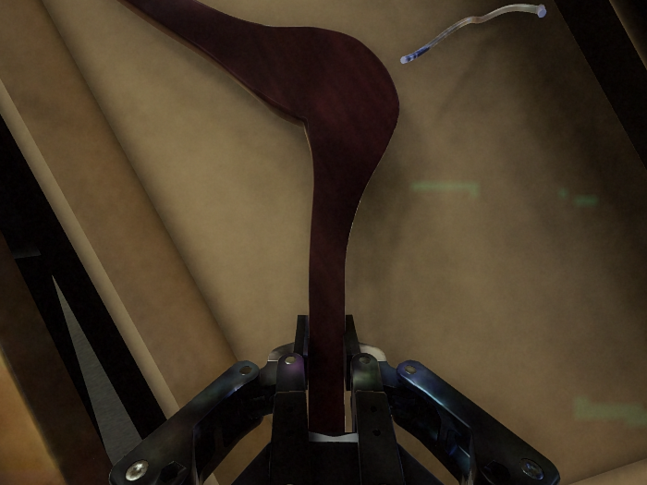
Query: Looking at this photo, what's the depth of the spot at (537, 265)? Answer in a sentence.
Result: The distance from the camera to the spot at (537, 265) comes out to 19.3 cm.
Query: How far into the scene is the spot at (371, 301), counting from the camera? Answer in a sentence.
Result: Seen from the camera, the spot at (371, 301) lies at a depth of 20.7 cm.
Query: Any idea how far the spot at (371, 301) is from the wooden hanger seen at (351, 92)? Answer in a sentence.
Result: A straight line from the spot at (371, 301) to the wooden hanger seen at (351, 92) would be 13.0 cm long.
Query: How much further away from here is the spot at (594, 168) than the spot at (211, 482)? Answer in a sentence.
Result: With the spot at (211, 482) set to zero depth, the spot at (594, 168) sits at 2.8 cm.
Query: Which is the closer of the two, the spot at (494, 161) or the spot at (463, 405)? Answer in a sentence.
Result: Of the spot at (494, 161) and the spot at (463, 405), the shallower in depth is the spot at (463, 405).
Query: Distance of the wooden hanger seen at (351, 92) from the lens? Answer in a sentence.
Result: The wooden hanger seen at (351, 92) lies at roughly 15.8 cm from the camera.
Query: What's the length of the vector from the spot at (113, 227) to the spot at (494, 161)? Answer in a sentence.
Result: The distance separating the spot at (113, 227) and the spot at (494, 161) is roughly 23.5 cm.
